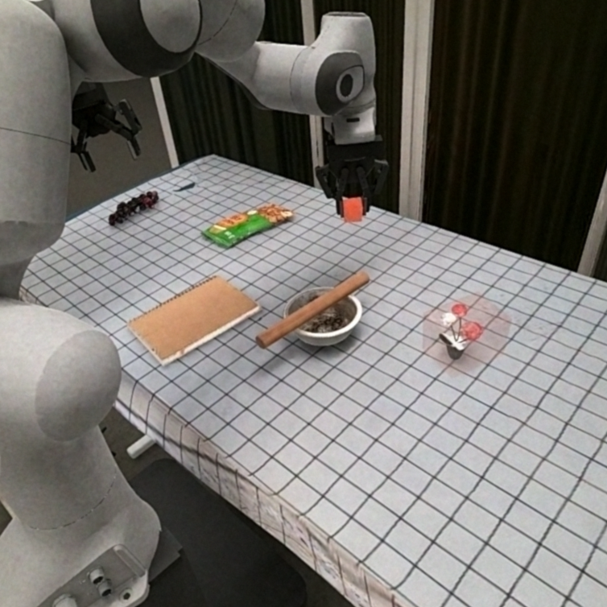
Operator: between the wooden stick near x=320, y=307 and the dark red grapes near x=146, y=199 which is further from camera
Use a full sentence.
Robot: In terms of distance to the camera, between the wooden stick near x=320, y=307 and the dark red grapes near x=146, y=199 the larger belongs to the dark red grapes.
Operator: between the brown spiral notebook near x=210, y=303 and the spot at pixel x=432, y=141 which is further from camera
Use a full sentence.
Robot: In terms of distance to the camera, between the brown spiral notebook near x=210, y=303 and the spot at pixel x=432, y=141 the larger belongs to the spot at pixel x=432, y=141.
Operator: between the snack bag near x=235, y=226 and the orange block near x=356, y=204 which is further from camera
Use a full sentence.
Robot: In terms of distance to the camera, between the snack bag near x=235, y=226 and the orange block near x=356, y=204 the larger belongs to the snack bag.
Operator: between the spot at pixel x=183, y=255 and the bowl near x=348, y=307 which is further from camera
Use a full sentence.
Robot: In terms of distance to the camera, between the spot at pixel x=183, y=255 and the bowl near x=348, y=307 the larger belongs to the spot at pixel x=183, y=255.
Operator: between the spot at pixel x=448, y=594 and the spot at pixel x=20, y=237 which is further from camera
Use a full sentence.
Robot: In terms of distance to the camera, between the spot at pixel x=448, y=594 and the spot at pixel x=20, y=237 the larger belongs to the spot at pixel x=448, y=594.
